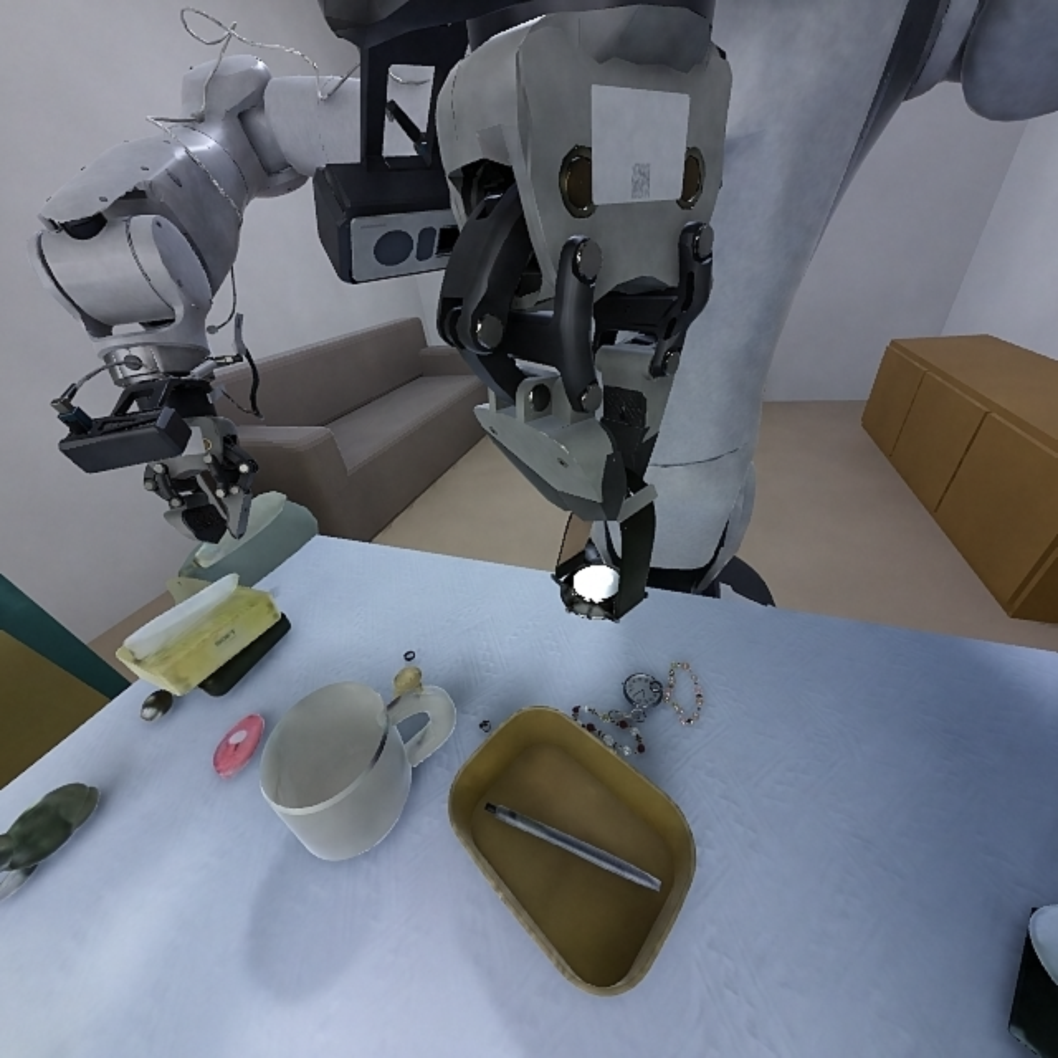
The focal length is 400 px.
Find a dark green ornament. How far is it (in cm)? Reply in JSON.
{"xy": [23, 837], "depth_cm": 33.8}
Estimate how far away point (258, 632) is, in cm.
49.8
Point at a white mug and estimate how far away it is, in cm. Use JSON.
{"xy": [336, 734], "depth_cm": 39.0}
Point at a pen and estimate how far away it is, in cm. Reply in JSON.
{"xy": [647, 880], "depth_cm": 29.2}
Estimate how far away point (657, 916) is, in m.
0.28
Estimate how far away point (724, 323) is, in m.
0.38
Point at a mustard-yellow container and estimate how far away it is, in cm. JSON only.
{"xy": [579, 906], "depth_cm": 29.0}
